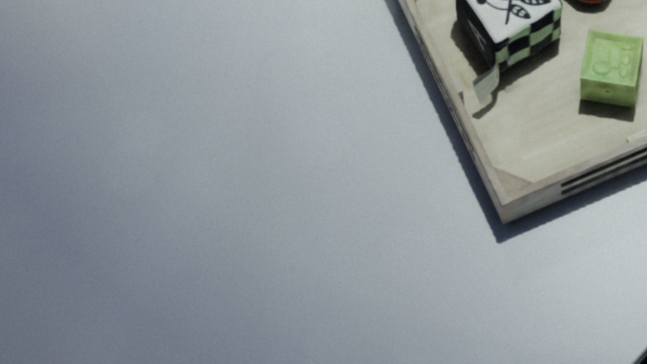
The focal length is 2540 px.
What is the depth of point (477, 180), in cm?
245.6
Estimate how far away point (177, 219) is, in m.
2.459
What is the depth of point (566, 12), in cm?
252.2
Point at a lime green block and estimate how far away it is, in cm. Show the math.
Location: (619, 58)
Edges: (605, 103), (616, 33)
Size in pixels = √((616 - 605)² + (103 - 33)²) = 71 px
True size ≈ 7.2 cm
Distance = focal length · true size / size in pixels = 2540 · 7.2 / 71 = 257.6 cm
